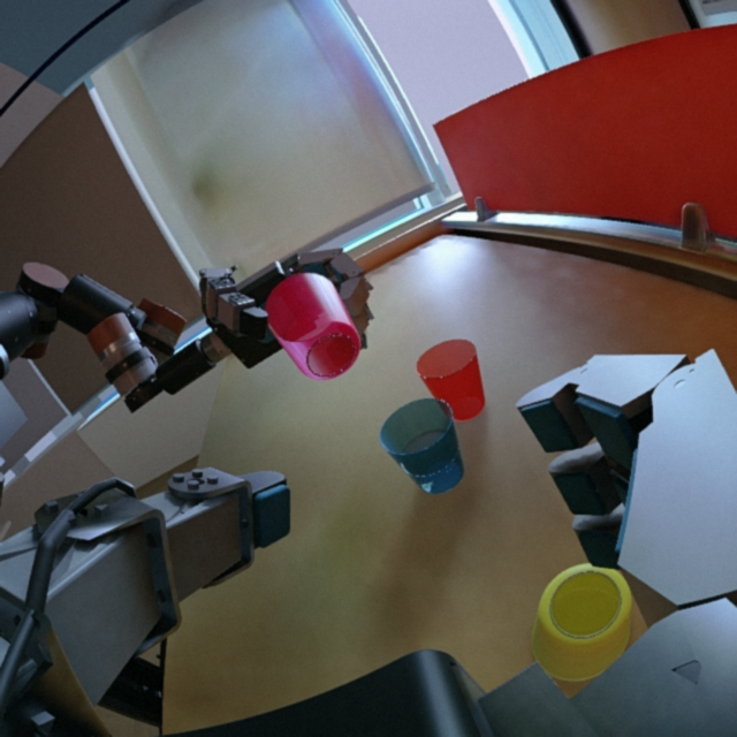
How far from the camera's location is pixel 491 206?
37.30 inches

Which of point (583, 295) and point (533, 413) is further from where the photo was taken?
point (583, 295)

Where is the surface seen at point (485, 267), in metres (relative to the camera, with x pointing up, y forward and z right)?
(0.246, 0.824, 0.285)

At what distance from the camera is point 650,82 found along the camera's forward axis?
29.4 cm

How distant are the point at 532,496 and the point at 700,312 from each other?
380mm

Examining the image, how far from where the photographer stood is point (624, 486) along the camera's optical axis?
0.090m

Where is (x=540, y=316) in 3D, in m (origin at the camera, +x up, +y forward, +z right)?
(0.087, 0.550, 0.287)

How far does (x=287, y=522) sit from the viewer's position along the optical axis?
12.8cm

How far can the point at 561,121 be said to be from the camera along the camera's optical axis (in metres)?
0.519

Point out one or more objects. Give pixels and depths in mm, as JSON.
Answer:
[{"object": "red plastic cup", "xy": [463, 375], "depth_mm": 394}, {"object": "pink plastic cup", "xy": [297, 319], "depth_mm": 289}, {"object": "blue plastic cup", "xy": [440, 458], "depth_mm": 328}]

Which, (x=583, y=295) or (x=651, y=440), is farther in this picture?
(x=583, y=295)

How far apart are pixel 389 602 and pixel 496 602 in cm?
10.0

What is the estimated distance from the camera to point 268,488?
12.3 centimetres

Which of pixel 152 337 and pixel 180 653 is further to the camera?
pixel 152 337

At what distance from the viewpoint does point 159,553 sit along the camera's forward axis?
75 millimetres

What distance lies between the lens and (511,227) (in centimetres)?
86.4

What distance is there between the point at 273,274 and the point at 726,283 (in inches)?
27.50

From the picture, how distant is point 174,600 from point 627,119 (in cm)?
74.2
